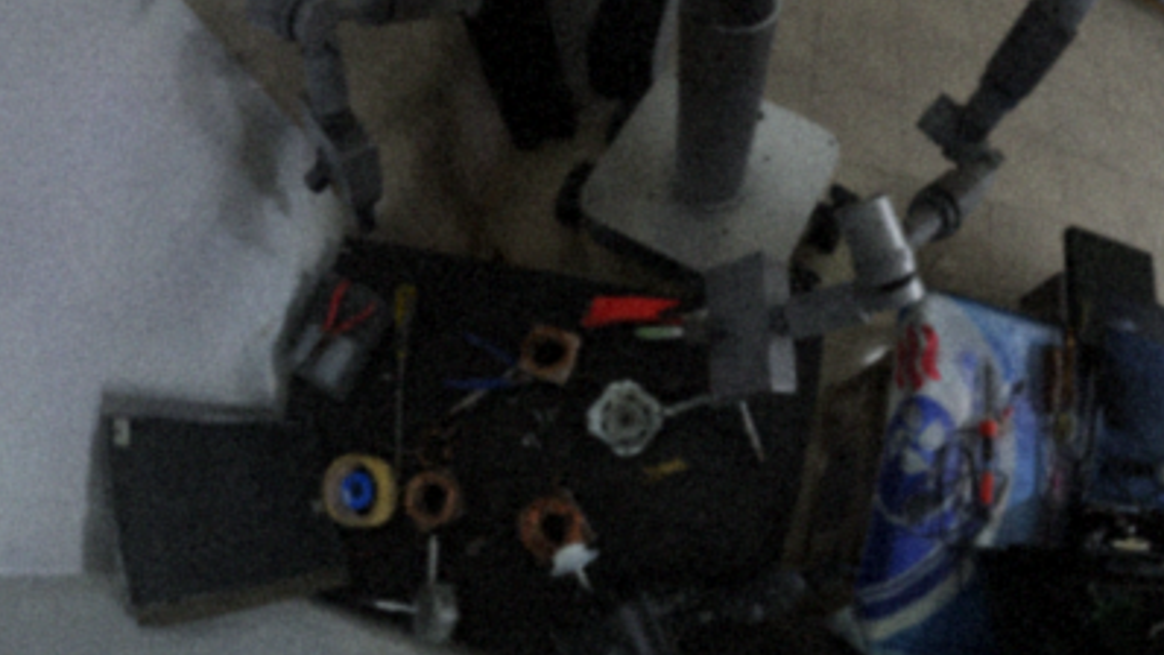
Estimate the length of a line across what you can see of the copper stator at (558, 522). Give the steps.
True size ~ 8.2 cm
Edge pixels: (523, 542), (581, 511)
Size in pixels = sqrt((581 - 523)**2 + (542 - 511)**2) = 66 px
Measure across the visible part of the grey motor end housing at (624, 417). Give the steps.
True size ~ 8.4 cm
Edge pixels: (604, 441), (646, 392)
Size in pixels = sqrt((646 - 604)**2 + (441 - 392)**2) = 65 px
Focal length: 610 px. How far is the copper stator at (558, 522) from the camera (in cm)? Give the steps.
Distance from the camera = focal length * true size / size in pixels = 610 * 8.2 / 66 = 75.8 cm
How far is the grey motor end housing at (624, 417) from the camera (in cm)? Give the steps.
Distance from the camera = focal length * true size / size in pixels = 610 * 8.4 / 65 = 78.8 cm
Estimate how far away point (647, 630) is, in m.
0.646
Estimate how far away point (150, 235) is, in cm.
55.9
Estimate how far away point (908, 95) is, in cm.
170.3
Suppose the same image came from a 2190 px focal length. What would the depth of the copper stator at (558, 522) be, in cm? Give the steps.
Distance from the camera = focal length * true size / size in pixels = 2190 * 8.2 / 66 = 272.1 cm
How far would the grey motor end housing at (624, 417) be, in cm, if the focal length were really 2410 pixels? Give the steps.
Distance from the camera = focal length * true size / size in pixels = 2410 * 8.4 / 65 = 311.4 cm
